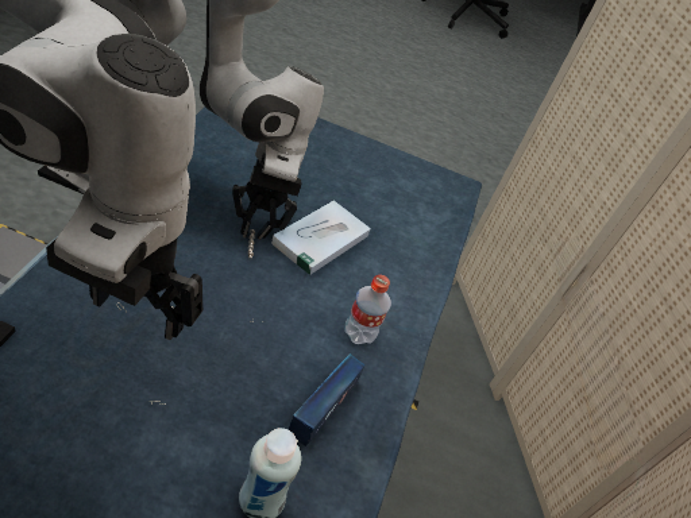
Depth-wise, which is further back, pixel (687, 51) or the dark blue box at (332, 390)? pixel (687, 51)
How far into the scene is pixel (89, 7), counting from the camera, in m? 0.578
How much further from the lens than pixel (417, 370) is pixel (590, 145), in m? 0.499
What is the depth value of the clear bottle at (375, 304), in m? 1.084
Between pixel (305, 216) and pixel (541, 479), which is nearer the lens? pixel (305, 216)
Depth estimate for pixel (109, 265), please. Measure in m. 0.541
